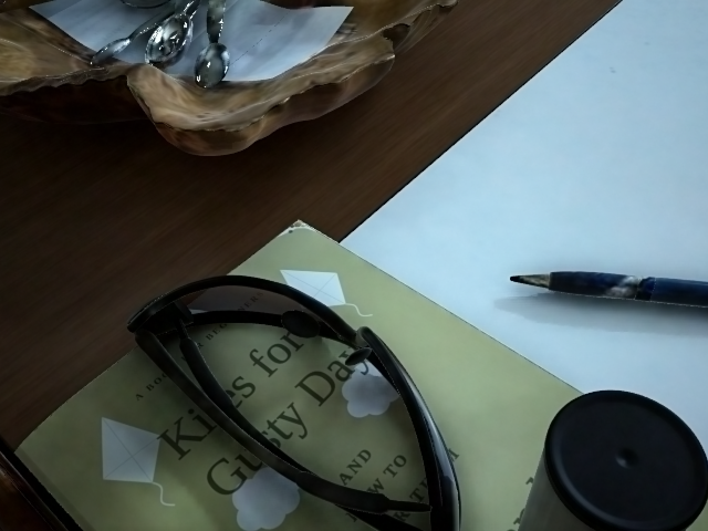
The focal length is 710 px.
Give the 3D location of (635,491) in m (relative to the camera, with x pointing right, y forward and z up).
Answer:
(0.054, 0.134, -0.043)

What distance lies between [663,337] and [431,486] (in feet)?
0.491

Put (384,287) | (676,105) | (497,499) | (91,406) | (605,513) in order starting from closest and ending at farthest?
(605,513) < (497,499) < (91,406) < (384,287) < (676,105)

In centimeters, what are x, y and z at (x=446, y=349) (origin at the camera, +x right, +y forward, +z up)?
(3.3, 25.3, -3.0)

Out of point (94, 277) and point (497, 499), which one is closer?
point (497, 499)

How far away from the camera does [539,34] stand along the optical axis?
446 mm

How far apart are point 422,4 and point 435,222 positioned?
0.432 ft

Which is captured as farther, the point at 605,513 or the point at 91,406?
the point at 91,406

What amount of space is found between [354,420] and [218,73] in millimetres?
228

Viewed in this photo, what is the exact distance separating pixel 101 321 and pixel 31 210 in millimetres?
89

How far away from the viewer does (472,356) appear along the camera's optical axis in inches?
9.86

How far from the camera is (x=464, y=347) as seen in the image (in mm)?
253

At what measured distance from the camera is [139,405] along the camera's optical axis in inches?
9.70

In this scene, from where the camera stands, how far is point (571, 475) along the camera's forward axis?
0.451 ft

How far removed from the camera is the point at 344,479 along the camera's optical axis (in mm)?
225

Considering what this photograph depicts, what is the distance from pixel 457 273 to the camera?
323 mm

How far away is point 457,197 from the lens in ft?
1.165

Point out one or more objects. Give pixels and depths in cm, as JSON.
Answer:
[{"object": "blue pen", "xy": [646, 291], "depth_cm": 29.8}]
